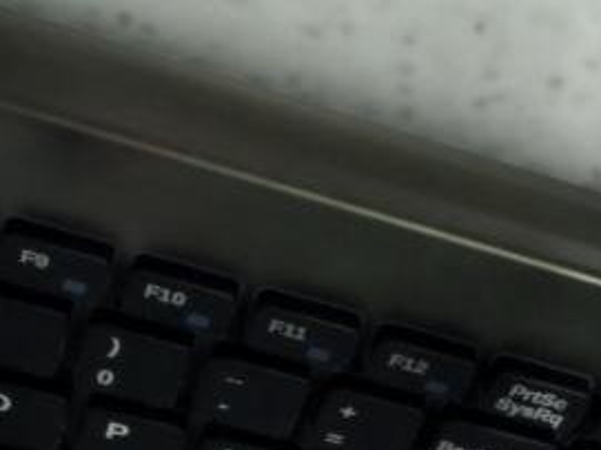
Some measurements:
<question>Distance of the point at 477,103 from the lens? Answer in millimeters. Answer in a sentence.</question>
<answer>The point at 477,103 sits about 189 mm away.</answer>
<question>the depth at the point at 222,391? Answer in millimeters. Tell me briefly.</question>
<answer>Around 197 mm.</answer>
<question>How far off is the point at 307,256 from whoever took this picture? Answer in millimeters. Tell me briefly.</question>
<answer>181 mm, roughly.</answer>
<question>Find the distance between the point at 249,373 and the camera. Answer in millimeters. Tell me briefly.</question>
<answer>Close to 194 mm.</answer>
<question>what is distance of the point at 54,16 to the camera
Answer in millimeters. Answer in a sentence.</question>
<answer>The camera is 186 mm from the point at 54,16.</answer>
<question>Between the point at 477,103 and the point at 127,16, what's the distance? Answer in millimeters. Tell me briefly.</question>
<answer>Close to 54 mm.</answer>
